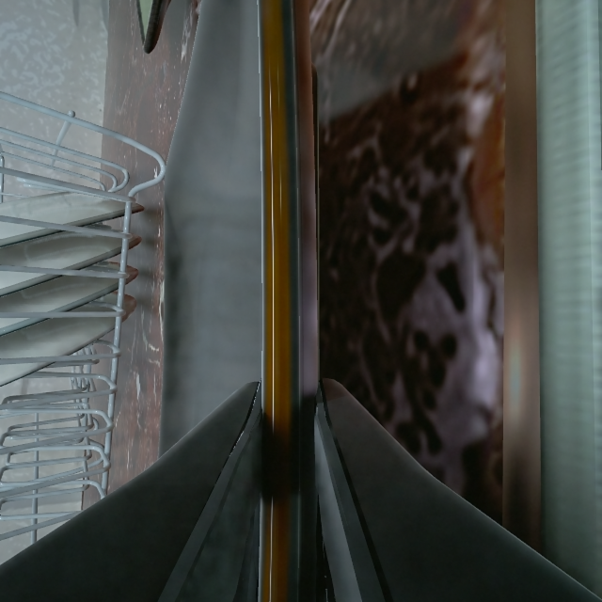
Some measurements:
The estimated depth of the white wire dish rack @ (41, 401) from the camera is 28.1 cm.
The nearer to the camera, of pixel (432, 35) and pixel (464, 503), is pixel (464, 503).
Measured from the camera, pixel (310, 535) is 6.1 cm away.
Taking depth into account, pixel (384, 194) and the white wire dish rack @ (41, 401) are 24.6 cm apart.
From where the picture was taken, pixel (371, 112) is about 12.8 cm away.
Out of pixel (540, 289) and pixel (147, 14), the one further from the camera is pixel (147, 14).
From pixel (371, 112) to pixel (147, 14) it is 27.2 cm.
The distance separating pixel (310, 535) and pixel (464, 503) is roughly 3.0 cm.
